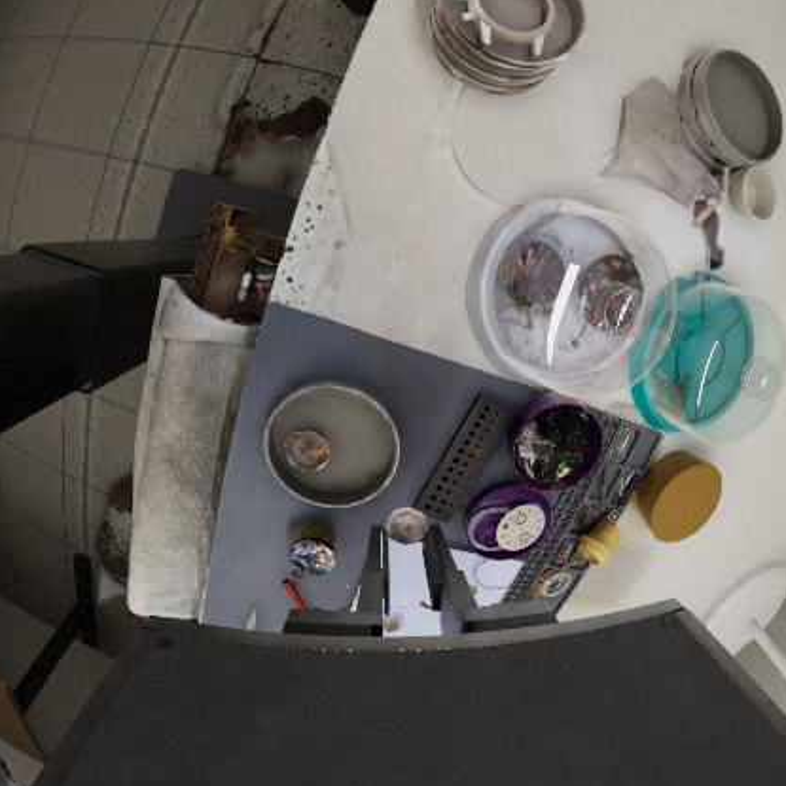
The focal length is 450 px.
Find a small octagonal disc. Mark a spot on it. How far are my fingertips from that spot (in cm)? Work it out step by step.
Where the fingertips would meet: at (405, 540), depth ~ 18.5 cm
Small octagonal disc: at (415, 523), depth ~ 17.9 cm
Ahead = object depth - fingertip depth = 17.9 - 18.5 = -0.6 cm
Right of the fingertips ~ 0.4 cm
Down from the fingertips ~ -1.1 cm
Distance = sqrt(ahead**2 + right**2 + down**2) = sqrt((-0.6)**2 + 0.4**2 + (-1.1)**2) = 1.3 cm
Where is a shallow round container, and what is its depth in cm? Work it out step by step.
Location: (345, 427)
Edges: (263, 444), (399, 444)
Span in pixels = 399 - 263 = 136 px
Physical span ~ 6.8 cm
Distance from the camera = focal length * physical span / span in pixels = 450 * 6.8 / 136 = 22.5 cm
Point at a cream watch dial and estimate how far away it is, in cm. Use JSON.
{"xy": [527, 521], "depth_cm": 23.8}
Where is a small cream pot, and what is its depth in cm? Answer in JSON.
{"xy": [760, 199], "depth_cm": 19.1}
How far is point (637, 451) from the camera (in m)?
0.236
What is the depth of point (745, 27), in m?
0.167
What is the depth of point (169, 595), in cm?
33.2
